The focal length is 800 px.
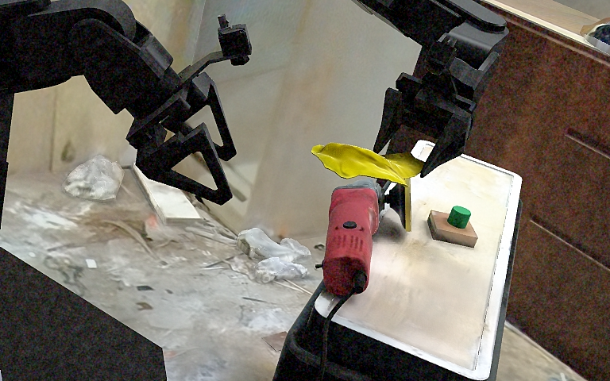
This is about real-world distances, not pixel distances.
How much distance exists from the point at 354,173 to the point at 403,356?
21.3 centimetres

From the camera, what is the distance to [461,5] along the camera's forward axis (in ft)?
3.490

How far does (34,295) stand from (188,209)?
3.252 feet

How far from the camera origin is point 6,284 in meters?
1.541

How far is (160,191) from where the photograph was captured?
2561 millimetres

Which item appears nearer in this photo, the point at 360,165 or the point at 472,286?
the point at 360,165

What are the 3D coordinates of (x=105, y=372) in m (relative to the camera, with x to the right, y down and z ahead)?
(-0.346, 0.315, 1.390)

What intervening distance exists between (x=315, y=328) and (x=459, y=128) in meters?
0.284

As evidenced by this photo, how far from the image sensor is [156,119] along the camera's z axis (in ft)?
2.296

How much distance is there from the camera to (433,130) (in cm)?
99.3

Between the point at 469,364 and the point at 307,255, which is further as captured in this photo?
the point at 307,255

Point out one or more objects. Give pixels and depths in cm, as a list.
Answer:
- crumpled wrapping (282,270): 231.1 cm
- wooden block (459,236): 118.7 cm
- yellow cloth (353,159): 88.7 cm
- crumpled white wrappings (260,242): 239.1 cm
- black cord (325,344): 87.8 cm
- crumpled plastic wrap (82,183): 246.6 cm

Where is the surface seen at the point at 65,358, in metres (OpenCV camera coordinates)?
(-0.416, 0.292, 1.397)

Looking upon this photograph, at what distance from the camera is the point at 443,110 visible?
94.8 cm

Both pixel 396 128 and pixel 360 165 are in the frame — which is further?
pixel 396 128

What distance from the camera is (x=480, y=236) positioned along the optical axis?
4.084 ft

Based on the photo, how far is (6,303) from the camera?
1489 mm

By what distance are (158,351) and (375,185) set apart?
1.912 feet
